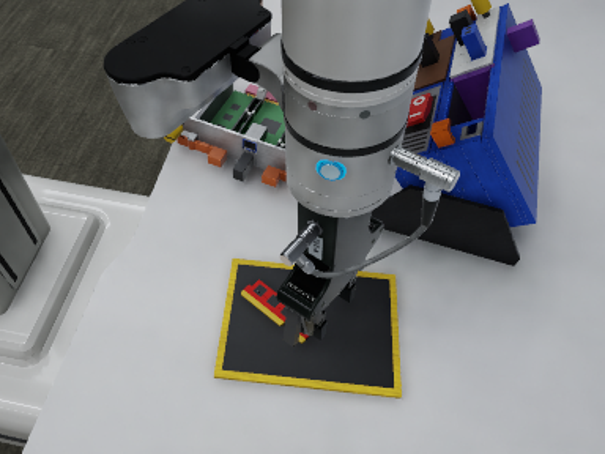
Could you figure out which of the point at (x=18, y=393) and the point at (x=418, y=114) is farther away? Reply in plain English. Of the point at (x=18, y=393) and the point at (x=418, y=114), the more distant from the viewpoint is the point at (x=18, y=393).
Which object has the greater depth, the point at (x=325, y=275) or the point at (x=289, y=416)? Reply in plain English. Looking at the point at (x=325, y=275) and the point at (x=289, y=416), the one further back is the point at (x=289, y=416).
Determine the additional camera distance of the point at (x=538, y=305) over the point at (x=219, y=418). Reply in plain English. Relative to the point at (x=219, y=418), the point at (x=538, y=305) is further back by 88 mm.
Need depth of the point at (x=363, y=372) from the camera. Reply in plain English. The camera sees the point at (x=363, y=372) at a depth of 438 mm.
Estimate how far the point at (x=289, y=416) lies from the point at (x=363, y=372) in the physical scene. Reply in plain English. The point at (x=289, y=416) lies at a distance from the point at (x=363, y=372) of about 72 mm.
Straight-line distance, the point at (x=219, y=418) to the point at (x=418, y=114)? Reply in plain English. A string stretched from the point at (x=219, y=418) to the point at (x=418, y=114) would measure 310 mm.
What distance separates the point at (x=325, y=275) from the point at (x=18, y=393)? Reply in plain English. The 3D distance between the point at (x=325, y=275) and the point at (x=18, y=393) comes to 746 mm.
